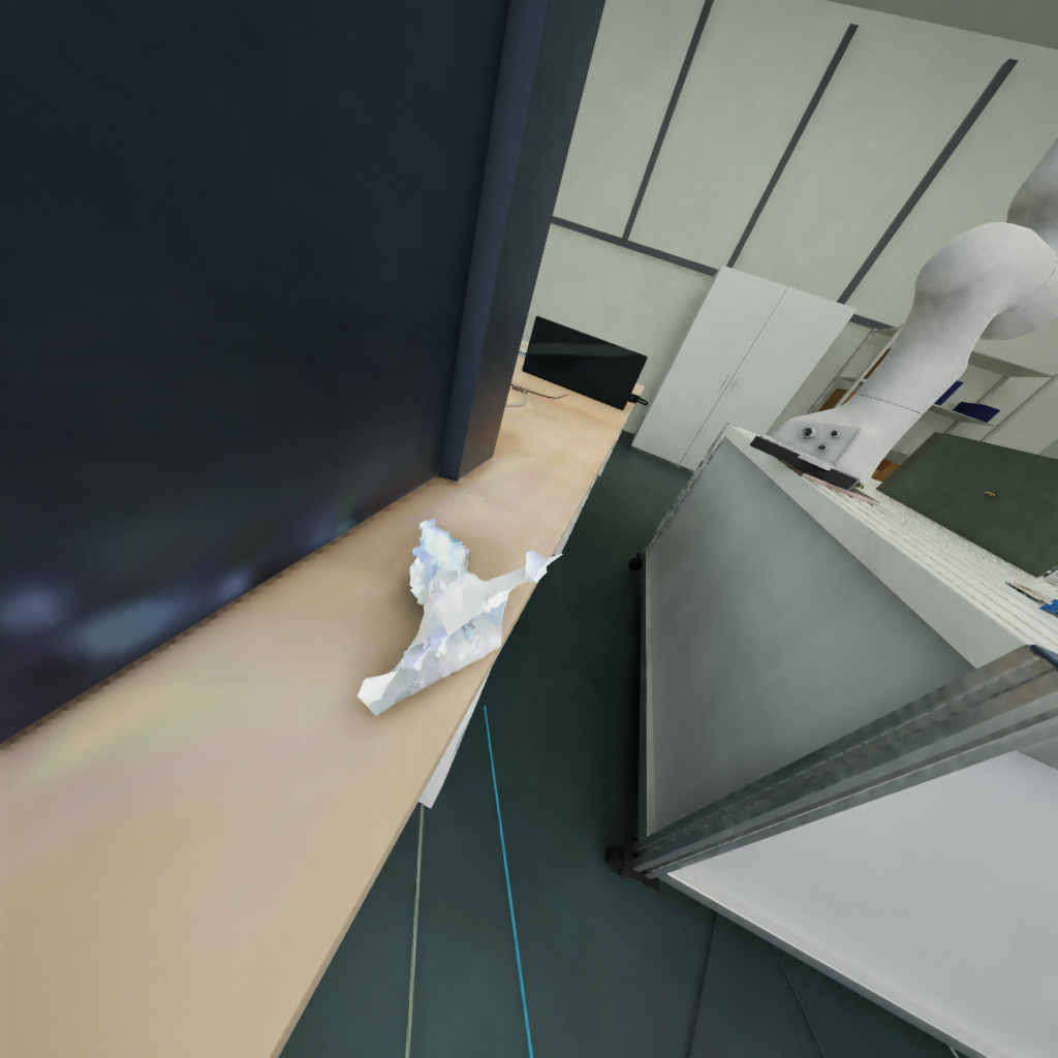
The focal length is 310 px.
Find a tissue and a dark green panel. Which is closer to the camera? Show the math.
Tissue: pixel (460, 610), depth ≈ 11.0 cm
Dark green panel: pixel (1001, 506), depth ≈ 60.2 cm
Compare the depths: 11.0 < 60.2
Answer: tissue
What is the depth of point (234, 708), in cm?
11.3
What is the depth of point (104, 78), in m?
0.06
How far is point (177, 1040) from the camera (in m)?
0.07
